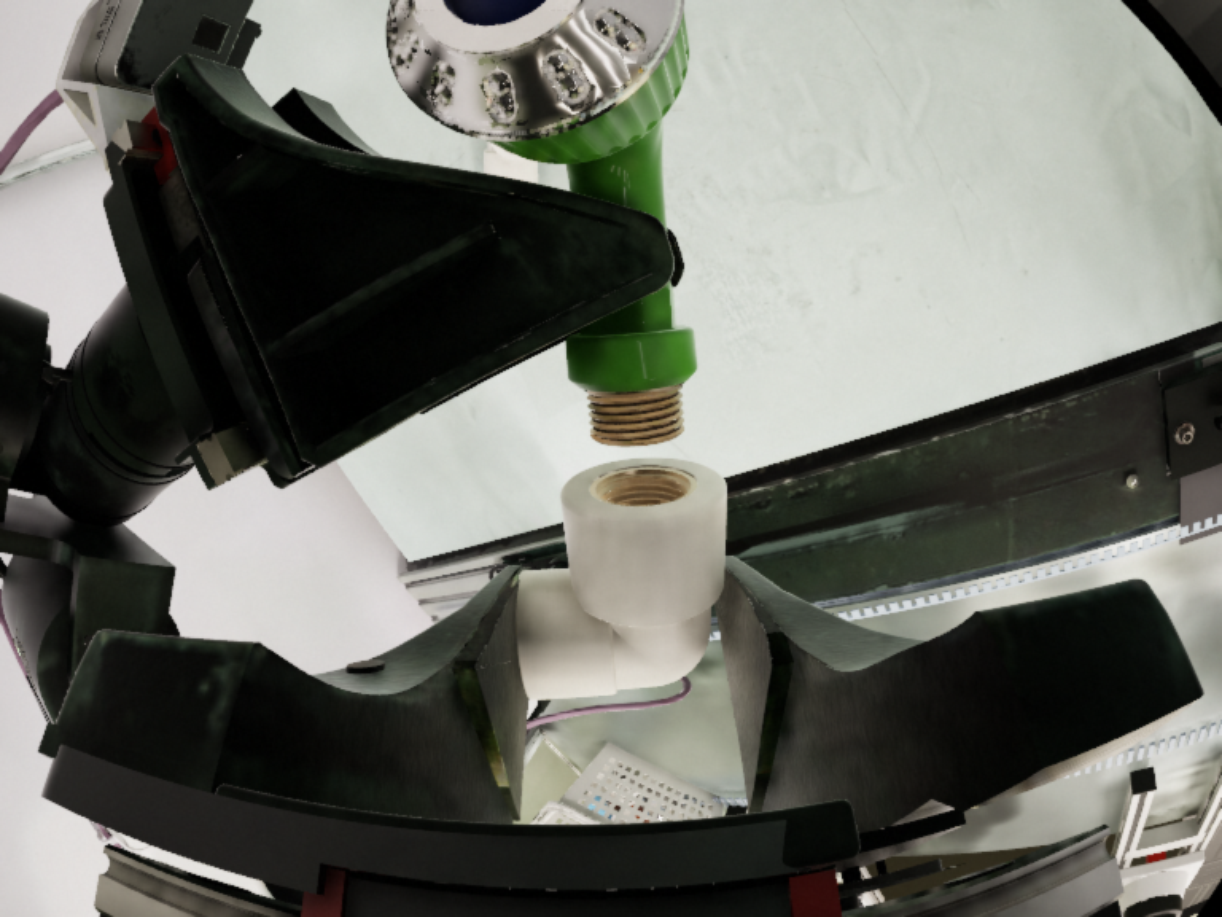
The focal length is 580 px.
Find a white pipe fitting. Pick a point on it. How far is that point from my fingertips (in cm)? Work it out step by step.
Where the fingertips would meet: pixel (619, 557), depth ~ 14.3 cm
White pipe fitting: pixel (629, 511), depth ~ 11.3 cm
Ahead = object depth - fingertip depth = 11.3 - 14.3 = -3.0 cm
Right of the fingertips ~ 0.1 cm
Down from the fingertips ~ -1.4 cm
Straight-line distance = sqrt(ahead**2 + right**2 + down**2) = sqrt((-3.0)**2 + 0.1**2 + (-1.4)**2) = 3.3 cm
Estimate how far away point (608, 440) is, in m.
0.118
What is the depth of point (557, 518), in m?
0.536
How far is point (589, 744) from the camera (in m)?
0.763
